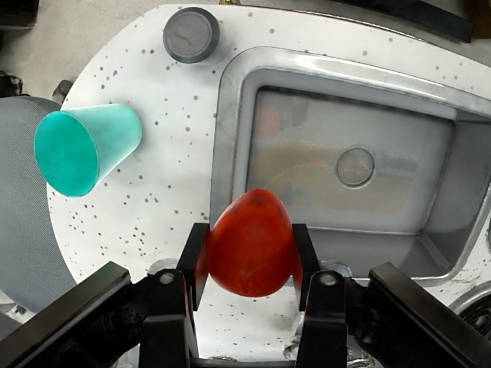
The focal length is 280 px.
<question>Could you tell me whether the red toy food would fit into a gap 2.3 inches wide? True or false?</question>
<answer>True.</answer>
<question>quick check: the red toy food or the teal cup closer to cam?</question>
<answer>The red toy food is closest.</answer>
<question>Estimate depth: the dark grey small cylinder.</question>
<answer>Roughly 4.6 inches.</answer>
